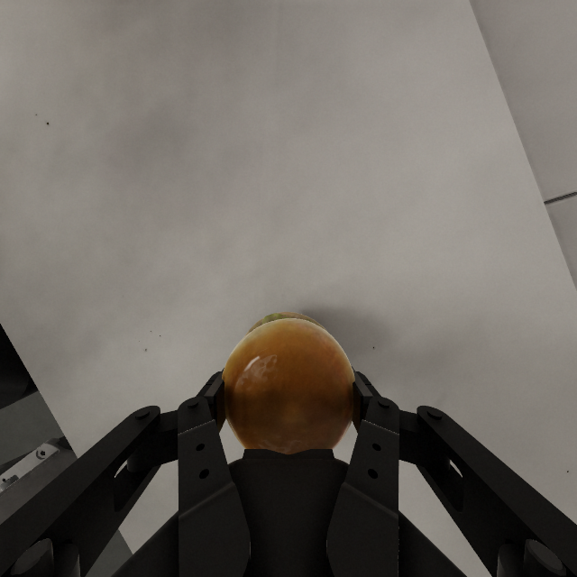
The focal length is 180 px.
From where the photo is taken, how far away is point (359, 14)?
175 mm

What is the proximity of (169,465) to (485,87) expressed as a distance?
535 millimetres

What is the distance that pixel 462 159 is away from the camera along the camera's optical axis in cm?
18.4

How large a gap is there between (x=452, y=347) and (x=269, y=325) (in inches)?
8.61

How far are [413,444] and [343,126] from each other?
257 millimetres

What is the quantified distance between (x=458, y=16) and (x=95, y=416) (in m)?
0.574

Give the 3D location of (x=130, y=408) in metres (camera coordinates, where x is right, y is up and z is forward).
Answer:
(-0.181, -0.137, 0.200)

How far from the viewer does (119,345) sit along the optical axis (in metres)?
0.196

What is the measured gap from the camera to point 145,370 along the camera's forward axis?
0.648 ft

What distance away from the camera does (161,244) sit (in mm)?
189

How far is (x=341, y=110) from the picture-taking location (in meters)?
0.181

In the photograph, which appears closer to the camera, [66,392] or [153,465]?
[153,465]

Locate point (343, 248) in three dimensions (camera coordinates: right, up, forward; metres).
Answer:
(0.060, 0.043, 0.189)

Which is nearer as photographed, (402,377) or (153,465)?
(153,465)

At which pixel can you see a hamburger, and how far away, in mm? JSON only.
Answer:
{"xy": [302, 407], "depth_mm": 90}

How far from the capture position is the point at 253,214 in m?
0.187

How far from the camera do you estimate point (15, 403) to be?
0.982 meters
